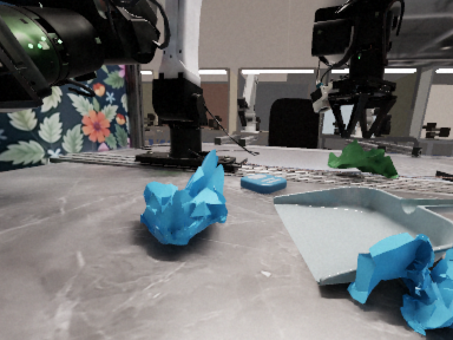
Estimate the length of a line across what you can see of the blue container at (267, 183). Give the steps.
True span: about 6.8 cm
Edges: (239, 183), (286, 183)
Span in pixels = 286 - 239 = 47 px
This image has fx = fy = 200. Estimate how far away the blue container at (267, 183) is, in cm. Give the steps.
Depth = focal length * true span / span in pixels = 200 * 6.8 / 47 = 28.9 cm
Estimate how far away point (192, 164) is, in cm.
39.0
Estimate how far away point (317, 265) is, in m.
0.136
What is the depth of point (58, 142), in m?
0.478
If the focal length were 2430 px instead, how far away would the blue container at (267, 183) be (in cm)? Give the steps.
Depth = focal length * true span / span in pixels = 2430 * 6.8 / 47 = 351.6 cm
